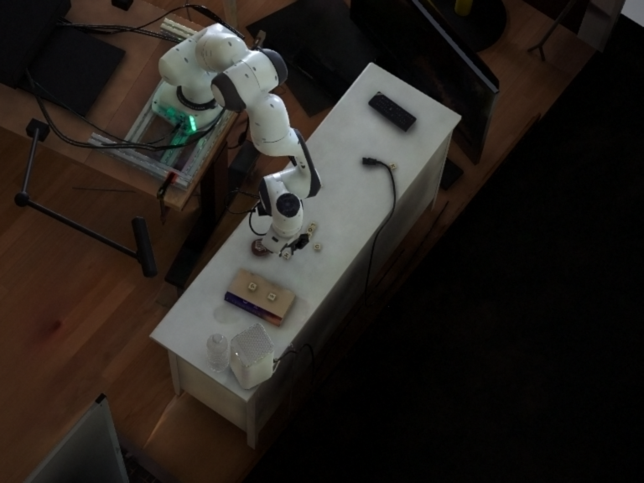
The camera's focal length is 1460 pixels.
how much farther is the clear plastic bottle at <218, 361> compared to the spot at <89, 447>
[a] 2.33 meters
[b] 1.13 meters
[b]
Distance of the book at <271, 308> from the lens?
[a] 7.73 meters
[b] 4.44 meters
[b]
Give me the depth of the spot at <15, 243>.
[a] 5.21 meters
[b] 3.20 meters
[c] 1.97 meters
[a]
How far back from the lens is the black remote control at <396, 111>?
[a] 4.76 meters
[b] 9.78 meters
[a]
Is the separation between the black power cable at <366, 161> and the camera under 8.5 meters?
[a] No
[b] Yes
[b]
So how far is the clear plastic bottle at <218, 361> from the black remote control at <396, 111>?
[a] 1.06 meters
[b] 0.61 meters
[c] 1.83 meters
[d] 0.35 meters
[a]
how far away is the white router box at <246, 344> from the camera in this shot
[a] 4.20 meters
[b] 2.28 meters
[a]
